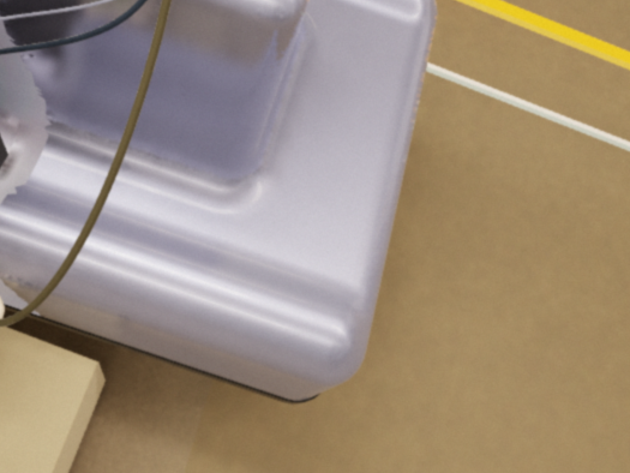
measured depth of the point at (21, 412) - 30.2 inches
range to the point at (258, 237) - 28.7 inches
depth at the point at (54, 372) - 31.2 inches
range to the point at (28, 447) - 29.8 inches
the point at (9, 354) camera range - 30.9 inches
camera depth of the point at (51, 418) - 30.5 inches
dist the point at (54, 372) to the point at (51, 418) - 2.2 inches
